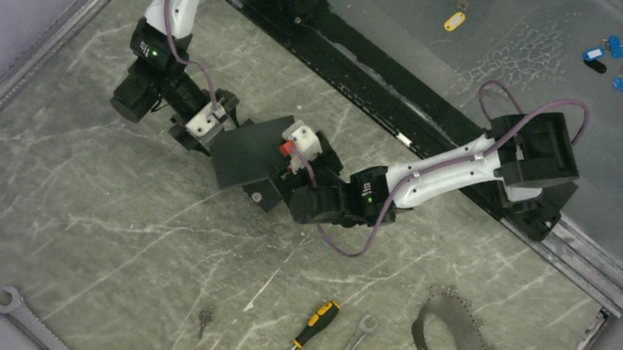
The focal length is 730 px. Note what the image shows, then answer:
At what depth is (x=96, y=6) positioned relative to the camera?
4.772ft

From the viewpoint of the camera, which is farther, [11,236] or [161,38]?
[11,236]

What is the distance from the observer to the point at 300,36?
1.428m

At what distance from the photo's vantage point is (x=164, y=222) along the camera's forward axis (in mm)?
1345

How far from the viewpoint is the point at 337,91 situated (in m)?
1.408

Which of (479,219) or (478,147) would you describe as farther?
(479,219)

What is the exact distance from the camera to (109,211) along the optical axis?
1.346m

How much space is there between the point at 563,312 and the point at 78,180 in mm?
928

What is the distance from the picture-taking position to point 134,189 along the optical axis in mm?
1356

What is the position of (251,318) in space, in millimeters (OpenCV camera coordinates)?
(-108, 260, 1313)

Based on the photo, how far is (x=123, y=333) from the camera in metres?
1.301

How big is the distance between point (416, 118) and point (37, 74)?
0.753 m

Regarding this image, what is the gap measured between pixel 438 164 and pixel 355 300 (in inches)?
16.71

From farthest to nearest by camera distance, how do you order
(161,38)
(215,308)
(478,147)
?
(215,308) → (161,38) → (478,147)

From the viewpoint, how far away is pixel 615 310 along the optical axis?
133.5 cm

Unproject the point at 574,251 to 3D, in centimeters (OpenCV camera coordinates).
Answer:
(49.3, 14.4, 136.4)

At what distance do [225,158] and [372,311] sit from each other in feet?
1.263
